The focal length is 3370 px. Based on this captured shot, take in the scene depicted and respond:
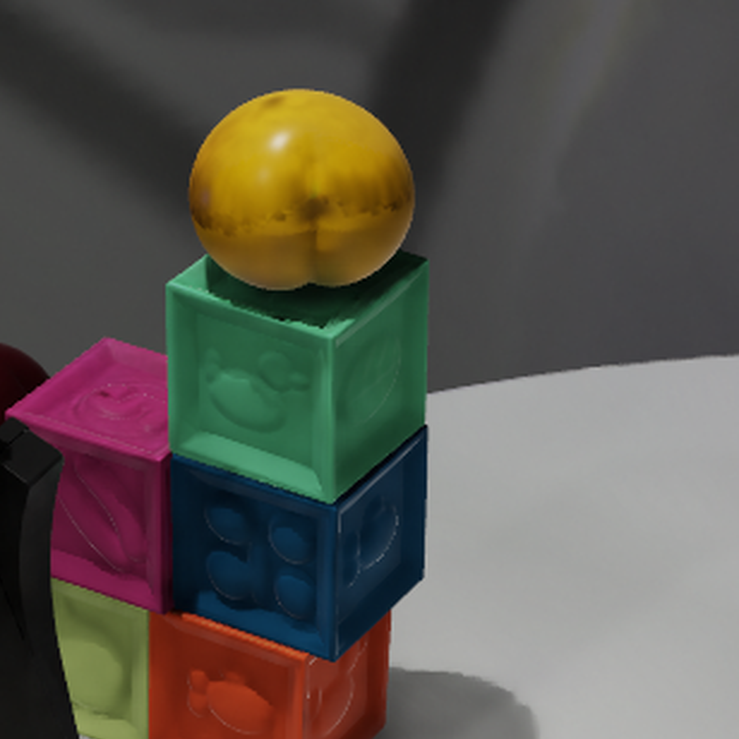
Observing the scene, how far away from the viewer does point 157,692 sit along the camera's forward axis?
3.288 ft

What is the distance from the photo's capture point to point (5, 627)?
2.873 ft

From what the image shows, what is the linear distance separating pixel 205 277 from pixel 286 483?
0.062 meters

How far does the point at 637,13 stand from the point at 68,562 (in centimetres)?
102.9

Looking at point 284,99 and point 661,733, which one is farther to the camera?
point 661,733

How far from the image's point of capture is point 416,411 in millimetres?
975

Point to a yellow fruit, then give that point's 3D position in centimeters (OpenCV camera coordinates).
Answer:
[332, 205], at (-1.0, -4.4, 90.8)

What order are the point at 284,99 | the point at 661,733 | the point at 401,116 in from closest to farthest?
the point at 284,99
the point at 661,733
the point at 401,116

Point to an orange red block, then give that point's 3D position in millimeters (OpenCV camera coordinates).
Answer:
(248,718), at (-36, 103, 989)

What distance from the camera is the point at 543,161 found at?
2038 millimetres

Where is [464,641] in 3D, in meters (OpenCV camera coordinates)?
(0.030, 0.087, 1.074)

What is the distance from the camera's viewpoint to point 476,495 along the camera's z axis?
45.41 inches

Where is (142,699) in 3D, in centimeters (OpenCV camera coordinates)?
(-6.8, 9.8, 100.4)

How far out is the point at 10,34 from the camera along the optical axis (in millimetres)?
2208

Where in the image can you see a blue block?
[241,577]

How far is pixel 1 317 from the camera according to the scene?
2.318 metres

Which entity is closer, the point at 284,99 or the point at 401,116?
the point at 284,99

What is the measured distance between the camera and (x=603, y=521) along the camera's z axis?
114.0 centimetres

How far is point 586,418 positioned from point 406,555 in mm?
216

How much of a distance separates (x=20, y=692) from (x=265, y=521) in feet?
0.355
